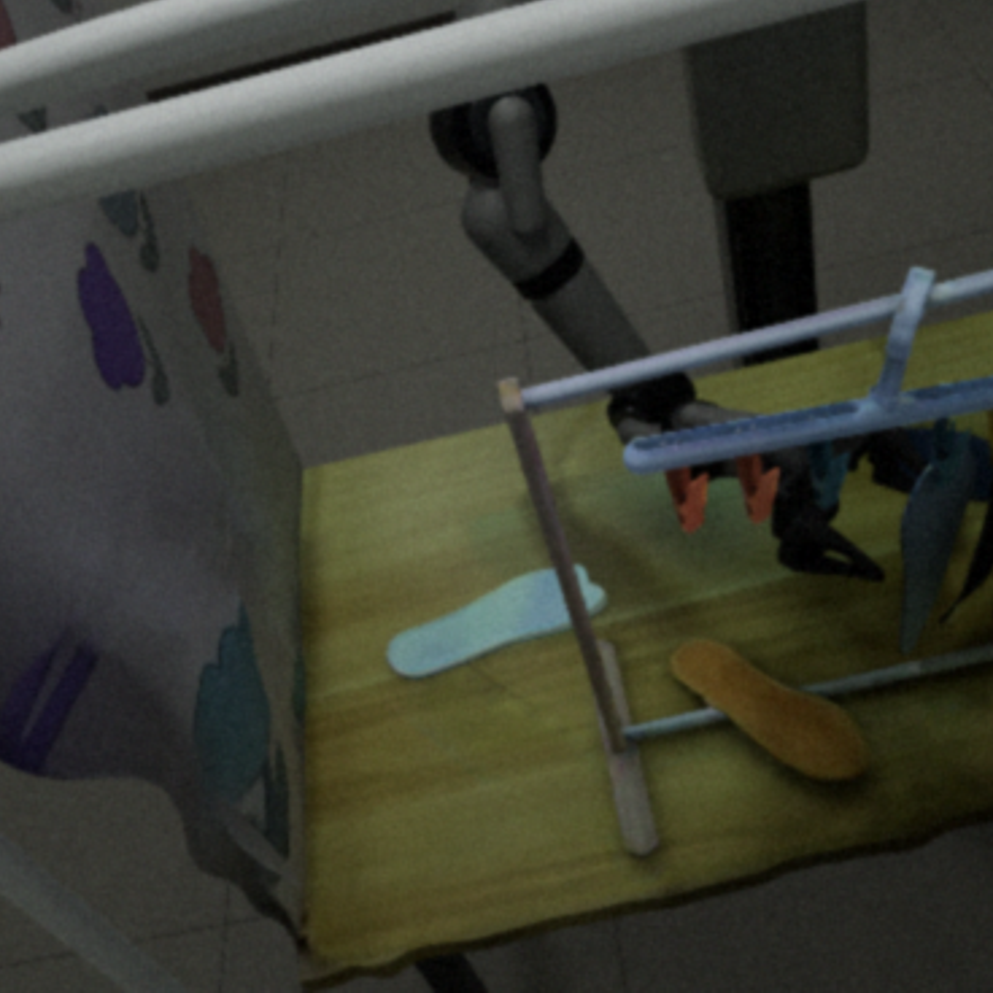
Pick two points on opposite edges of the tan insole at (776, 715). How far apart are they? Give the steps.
True span ~ 20.6 cm
Opposite edges: (669, 658), (868, 765)
Span in pixels = sqrt((868 - 669)**2 + (765 - 658)**2) = 226 px
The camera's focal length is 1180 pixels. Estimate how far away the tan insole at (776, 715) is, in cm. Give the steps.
Distance = focal length * true span / span in pixels = 1180 * 20.6 / 226 = 107.6 cm
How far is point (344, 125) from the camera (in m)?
0.374
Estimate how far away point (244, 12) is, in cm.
40.8
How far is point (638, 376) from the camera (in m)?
0.732
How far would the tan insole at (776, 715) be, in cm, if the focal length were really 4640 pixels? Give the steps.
Distance = focal length * true span / span in pixels = 4640 * 20.6 / 226 = 422.9 cm
